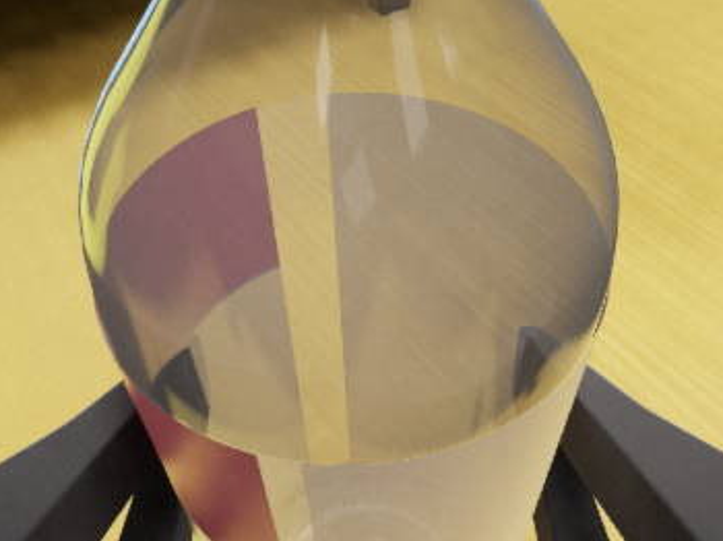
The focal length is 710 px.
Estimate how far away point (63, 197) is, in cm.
28.8
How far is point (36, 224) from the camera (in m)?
0.277
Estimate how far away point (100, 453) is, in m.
0.075
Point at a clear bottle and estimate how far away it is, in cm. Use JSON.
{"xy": [302, 378], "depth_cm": 5.3}
